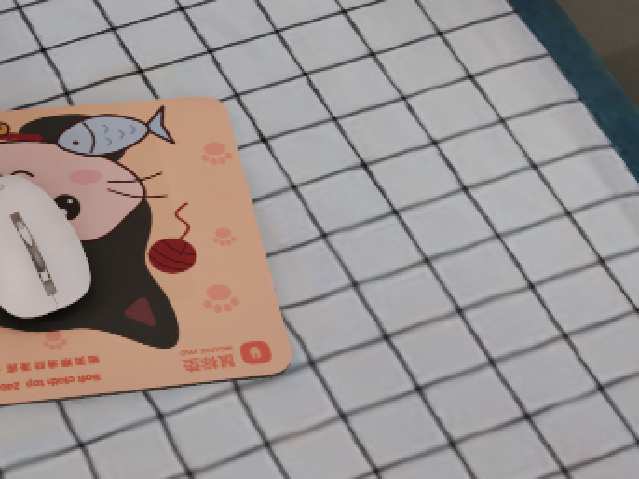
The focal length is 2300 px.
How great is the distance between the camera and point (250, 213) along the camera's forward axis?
133.6cm

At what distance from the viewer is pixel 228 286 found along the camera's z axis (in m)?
1.30

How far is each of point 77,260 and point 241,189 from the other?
12.0cm

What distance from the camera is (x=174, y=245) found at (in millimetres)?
1315

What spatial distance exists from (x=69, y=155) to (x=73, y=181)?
0.02 m

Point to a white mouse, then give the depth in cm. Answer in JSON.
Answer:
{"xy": [40, 267], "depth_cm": 126.2}

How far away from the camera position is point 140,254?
130.8 centimetres

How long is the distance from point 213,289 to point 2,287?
0.12 meters

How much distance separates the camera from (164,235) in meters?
1.32

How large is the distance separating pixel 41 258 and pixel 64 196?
71 mm

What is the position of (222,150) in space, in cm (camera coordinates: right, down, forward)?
(-5.7, -5.3, 136.3)

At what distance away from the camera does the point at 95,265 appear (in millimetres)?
1299

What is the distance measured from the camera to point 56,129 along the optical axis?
1357mm

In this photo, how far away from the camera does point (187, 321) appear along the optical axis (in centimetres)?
128.4

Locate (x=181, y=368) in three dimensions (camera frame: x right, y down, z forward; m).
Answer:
(-0.076, 0.071, 1.264)
